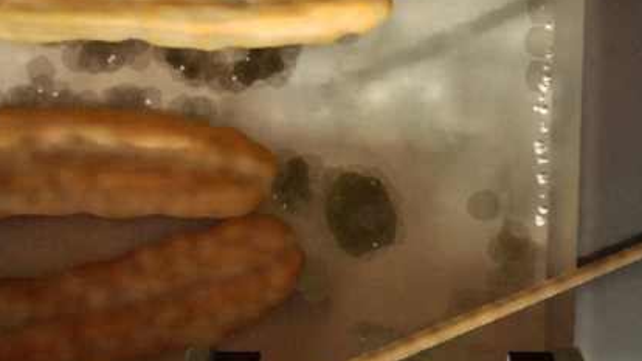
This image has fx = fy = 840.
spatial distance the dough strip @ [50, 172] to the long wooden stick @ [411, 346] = 28.4 centimetres.
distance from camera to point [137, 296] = 54.0 centimetres.
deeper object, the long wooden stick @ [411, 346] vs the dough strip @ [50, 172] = The dough strip.
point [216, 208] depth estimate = 53.1 centimetres.
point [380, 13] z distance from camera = 51.6 centimetres.
